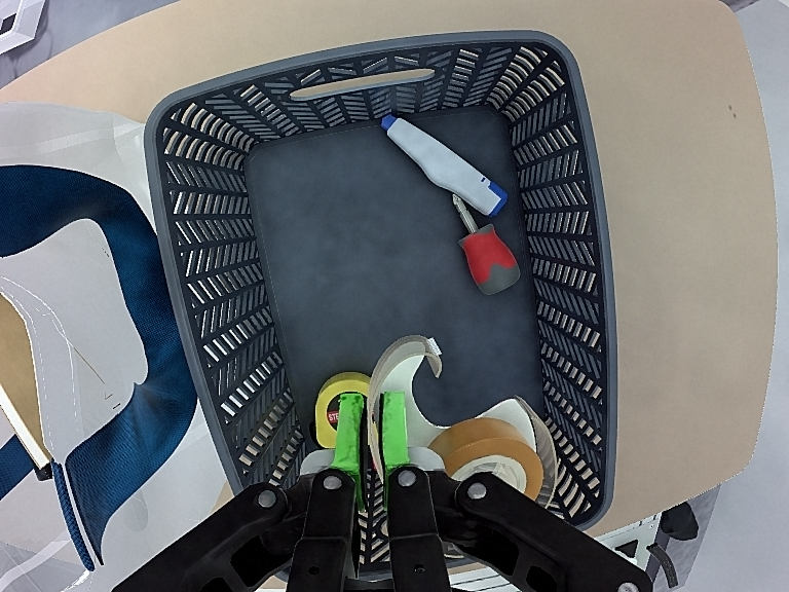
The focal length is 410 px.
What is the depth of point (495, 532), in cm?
10.5
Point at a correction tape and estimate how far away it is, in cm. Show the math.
Location: (484, 198)
Opposite edges: (382, 121), (499, 209)
Size in the image = √((499 - 382)² + (209 - 121)²) = 146 px
True size ≈ 10.7 cm
Distance from the camera = focal length × true size / size in the image = 410 × 10.7 / 146 = 30.0 cm
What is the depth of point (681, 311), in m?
0.328
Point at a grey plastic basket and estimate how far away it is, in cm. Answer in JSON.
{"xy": [403, 264], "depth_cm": 30.7}
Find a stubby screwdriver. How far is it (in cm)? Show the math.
Location: (492, 279)
Opposite edges: (458, 197), (504, 288)
Size in the image = √((504 - 458)² + (288 - 197)²) = 102 px
True size ≈ 7.4 cm
Distance from the camera = focal length × true size / size in the image = 410 × 7.4 / 102 = 29.7 cm
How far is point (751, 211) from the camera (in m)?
0.317
